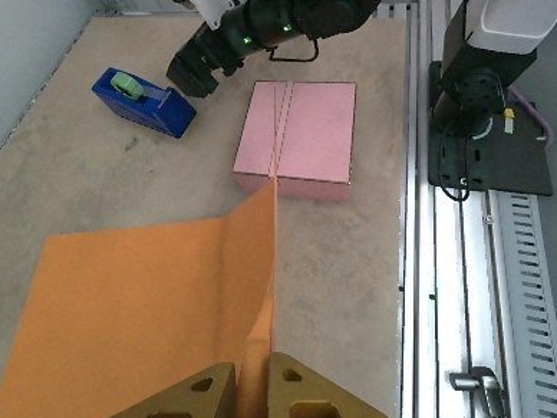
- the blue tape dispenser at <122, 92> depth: 417 millimetres
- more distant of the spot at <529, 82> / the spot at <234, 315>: the spot at <529, 82>
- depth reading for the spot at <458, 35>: 238 millimetres
